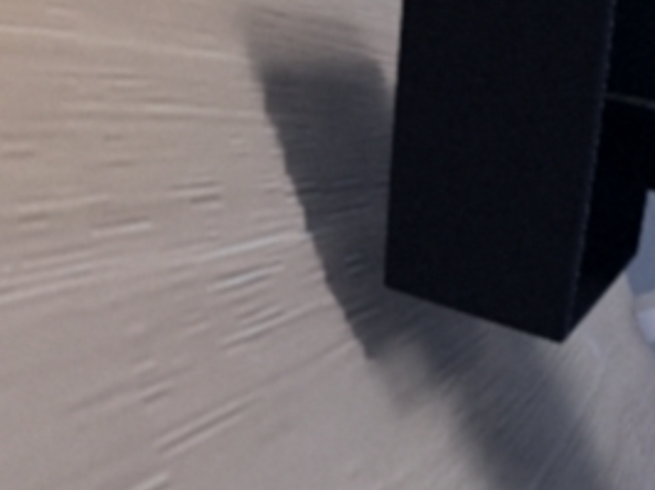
How far is the black box at (572, 20) from me, looking through this camera, in millimetres? Leave out the unit.
Answer: 97
Distance of point (602, 82) from the lens, in millimetres? Leave out the unit.
Answer: 97
How much more remote from the camera is point (321, 281) than point (33, 156), in millimetres? Leave out the unit.
Answer: 47
Could you estimate how far point (210, 365) is from the camera, in millimetres? Leave out the unit.
Answer: 113
